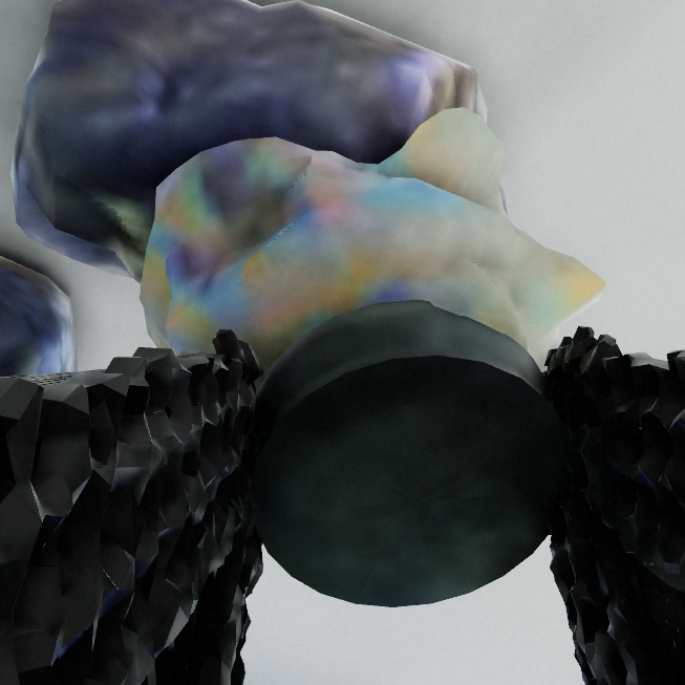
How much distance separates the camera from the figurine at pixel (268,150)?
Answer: about 8.2 cm
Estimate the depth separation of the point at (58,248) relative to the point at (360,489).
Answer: about 3.8 cm
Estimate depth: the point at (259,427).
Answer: about 7.2 cm
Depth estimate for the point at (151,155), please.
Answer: about 9.6 cm
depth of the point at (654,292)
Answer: about 15.4 cm
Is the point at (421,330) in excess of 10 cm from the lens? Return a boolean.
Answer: false
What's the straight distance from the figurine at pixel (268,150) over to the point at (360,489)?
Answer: about 3.4 cm
